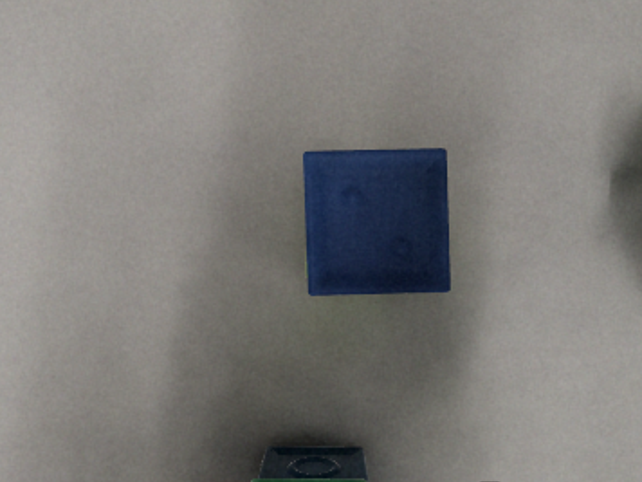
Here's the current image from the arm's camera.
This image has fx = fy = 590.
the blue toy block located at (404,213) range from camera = 0.22m
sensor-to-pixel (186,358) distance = 0.33m
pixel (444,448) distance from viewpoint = 0.32m
